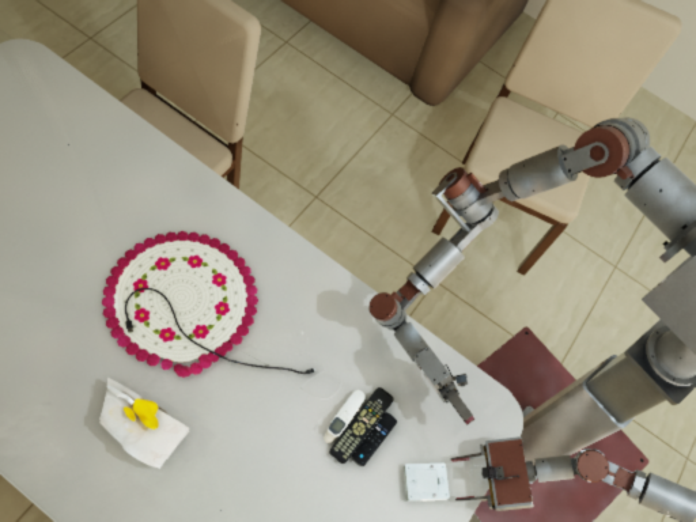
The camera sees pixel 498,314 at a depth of 2.84 m.
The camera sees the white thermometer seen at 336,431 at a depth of 1.70 m.
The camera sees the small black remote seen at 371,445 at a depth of 1.72 m.
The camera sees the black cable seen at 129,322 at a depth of 1.76 m.
